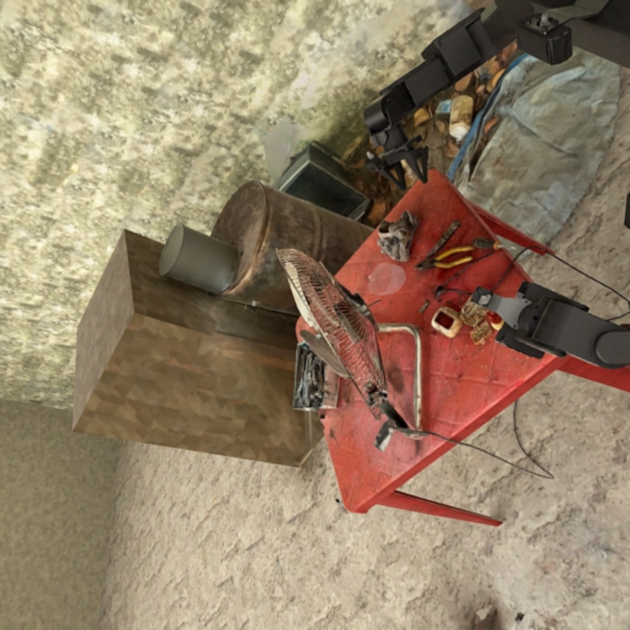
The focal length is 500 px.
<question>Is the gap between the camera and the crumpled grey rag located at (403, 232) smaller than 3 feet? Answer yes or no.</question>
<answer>No.</answer>
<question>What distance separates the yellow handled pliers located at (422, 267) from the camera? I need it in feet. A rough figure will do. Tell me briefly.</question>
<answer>It's roughly 4 feet from the lens.</answer>
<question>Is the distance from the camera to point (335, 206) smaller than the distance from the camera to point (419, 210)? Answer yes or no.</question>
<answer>No.</answer>
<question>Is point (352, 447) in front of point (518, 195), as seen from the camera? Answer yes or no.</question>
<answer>Yes.</answer>
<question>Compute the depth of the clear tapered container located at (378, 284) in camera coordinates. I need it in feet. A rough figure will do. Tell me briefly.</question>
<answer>Roughly 5 feet from the viewpoint.</answer>
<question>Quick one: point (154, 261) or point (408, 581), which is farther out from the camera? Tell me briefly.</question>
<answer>Point (154, 261) is the farther one.</answer>
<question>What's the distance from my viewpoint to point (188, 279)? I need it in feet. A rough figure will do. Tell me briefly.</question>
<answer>Around 7 feet.</answer>
